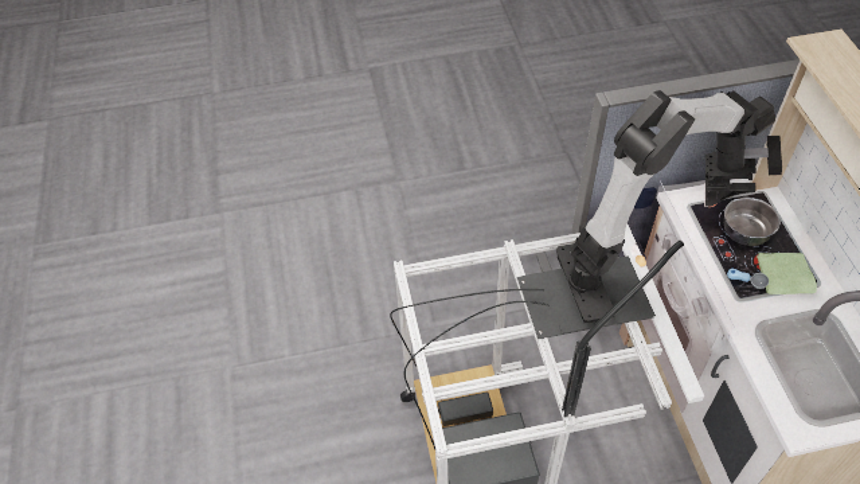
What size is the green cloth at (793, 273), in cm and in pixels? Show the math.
Actual span: about 10.6 cm
Opposite edges: (763, 273), (812, 273)
Span in pixels = 812 - 763 = 49 px
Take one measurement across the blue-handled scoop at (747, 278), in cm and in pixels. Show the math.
Actual span: about 8.4 cm
Opposite edges: (728, 276), (768, 282)
Span in pixels = sqrt((768 - 728)^2 + (282 - 276)^2) = 40 px
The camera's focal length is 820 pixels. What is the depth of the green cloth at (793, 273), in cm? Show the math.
Depth = focal length * actual span / span in pixels = 820 * 10.6 / 49 = 177.4 cm
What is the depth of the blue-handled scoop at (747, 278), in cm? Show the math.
Depth = focal length * actual span / span in pixels = 820 * 8.4 / 40 = 172.2 cm
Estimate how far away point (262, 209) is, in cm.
279.0
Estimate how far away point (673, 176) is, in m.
2.042
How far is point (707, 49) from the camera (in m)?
3.237
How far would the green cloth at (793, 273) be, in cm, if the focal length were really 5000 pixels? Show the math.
Depth = focal length * actual span / span in pixels = 5000 * 10.6 / 49 = 1081.6 cm
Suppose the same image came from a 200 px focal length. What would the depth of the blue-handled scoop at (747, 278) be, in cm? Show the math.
Depth = focal length * actual span / span in pixels = 200 * 8.4 / 40 = 42.0 cm
